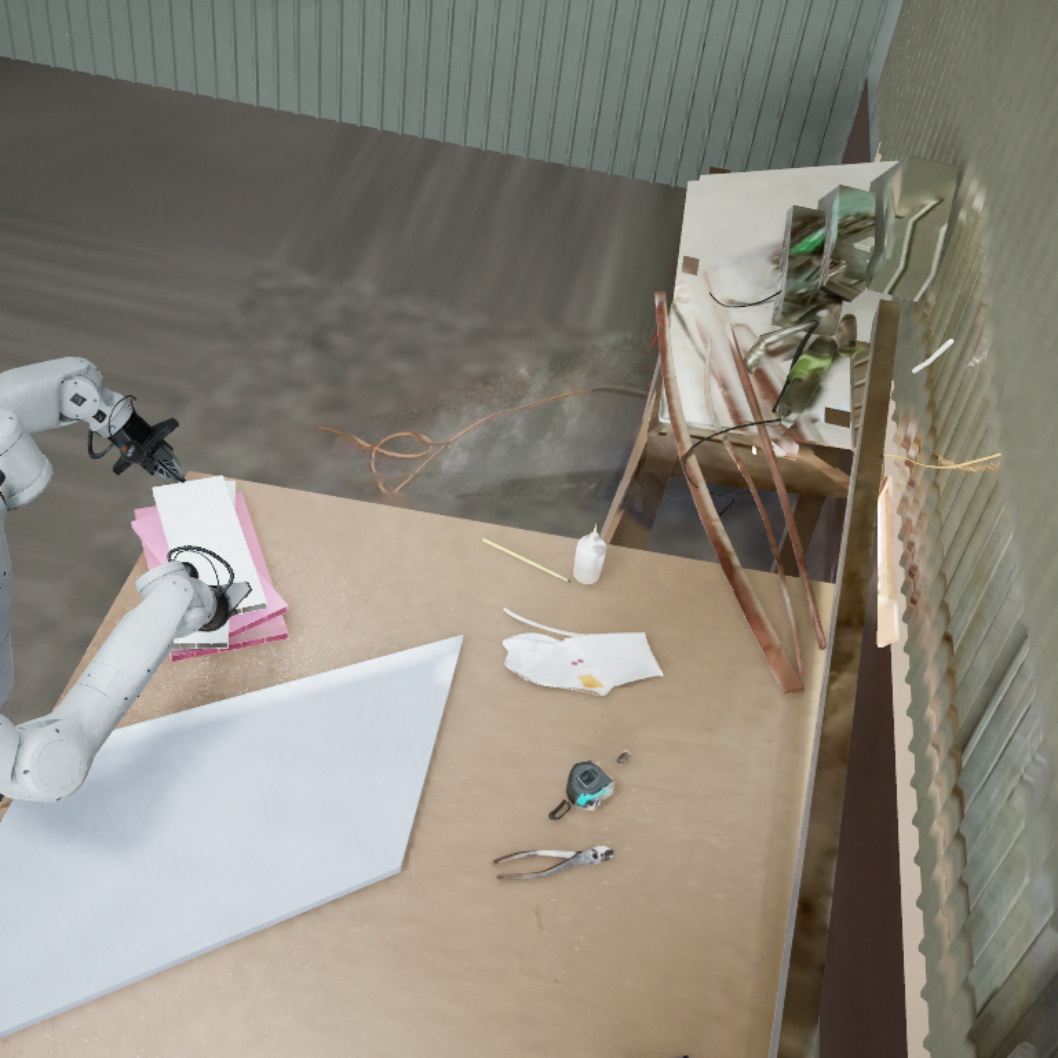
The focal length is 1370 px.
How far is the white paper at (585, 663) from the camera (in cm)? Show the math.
True span ≈ 27.4 cm
Endpoints: (507, 665), (658, 663)
Span in pixels = √((658 - 507)² + (665 - 663)²) = 151 px
Depth = focal length · true span / span in pixels = 1370 · 27.4 / 151 = 248.6 cm
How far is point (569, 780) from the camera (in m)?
2.211
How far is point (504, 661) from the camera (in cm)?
240.3
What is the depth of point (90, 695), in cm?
191.8
